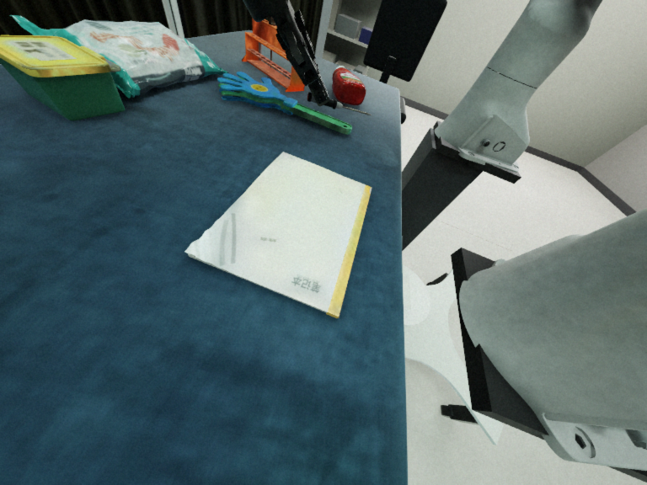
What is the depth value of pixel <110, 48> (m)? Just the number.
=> 0.279
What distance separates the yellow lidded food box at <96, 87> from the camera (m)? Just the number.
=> 0.242
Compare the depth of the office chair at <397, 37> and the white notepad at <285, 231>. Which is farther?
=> office chair
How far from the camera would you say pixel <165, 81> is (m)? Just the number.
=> 0.329
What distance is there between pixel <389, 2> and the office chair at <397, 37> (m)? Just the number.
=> 0.178
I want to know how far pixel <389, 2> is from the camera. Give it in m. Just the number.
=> 1.273
